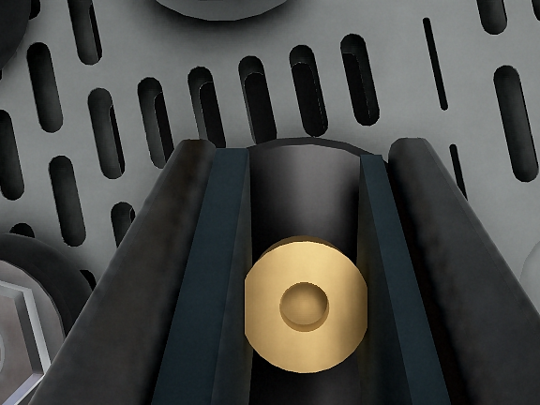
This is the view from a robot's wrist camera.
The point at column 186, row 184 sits 6.5 cm from the camera.
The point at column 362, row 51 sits 12.7 cm from the camera.
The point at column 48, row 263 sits 10.8 cm from the camera.
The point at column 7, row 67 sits 11.5 cm from the camera.
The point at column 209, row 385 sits 4.2 cm from the camera.
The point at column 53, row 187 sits 12.8 cm from the camera.
